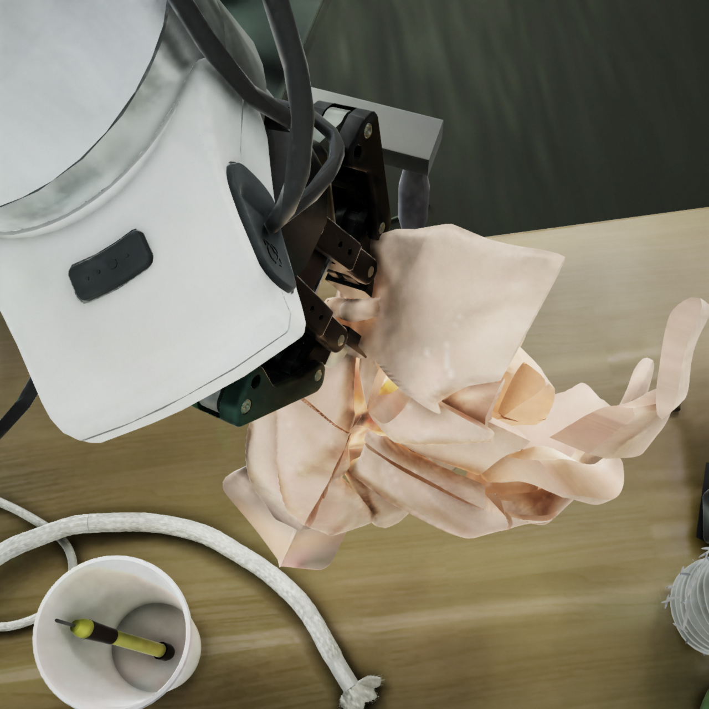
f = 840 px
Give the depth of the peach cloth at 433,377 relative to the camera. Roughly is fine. 31 centimeters
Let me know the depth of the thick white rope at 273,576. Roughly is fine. 58 centimeters
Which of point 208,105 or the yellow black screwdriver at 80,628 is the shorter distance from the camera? point 208,105
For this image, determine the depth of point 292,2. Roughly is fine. 52 centimeters
